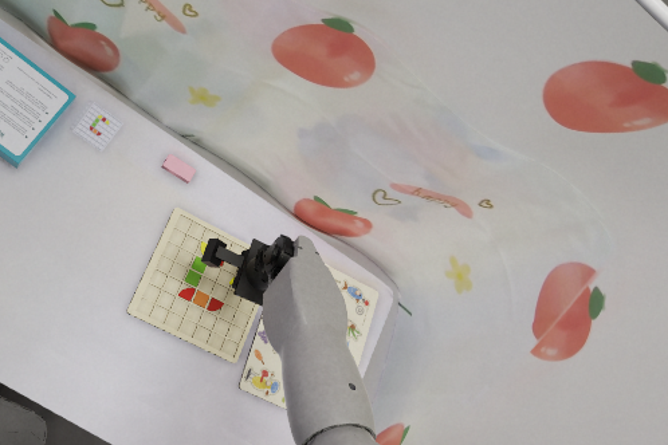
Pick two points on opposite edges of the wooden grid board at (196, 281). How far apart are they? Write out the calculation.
Real size: about 22.1 cm
Edges: (150, 259), (257, 310)
Apparent size = sqrt((257 - 150)^2 + (310 - 259)^2) = 119 px
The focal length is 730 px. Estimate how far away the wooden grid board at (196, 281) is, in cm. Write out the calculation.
Distance = focal length * real size / apparent size = 730 * 22.1 / 119 = 135.6 cm
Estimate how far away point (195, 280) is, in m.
1.321
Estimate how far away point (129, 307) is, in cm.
126.6
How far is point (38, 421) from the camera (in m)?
1.647
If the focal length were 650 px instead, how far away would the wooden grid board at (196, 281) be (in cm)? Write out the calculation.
Distance = focal length * real size / apparent size = 650 * 22.1 / 119 = 120.7 cm
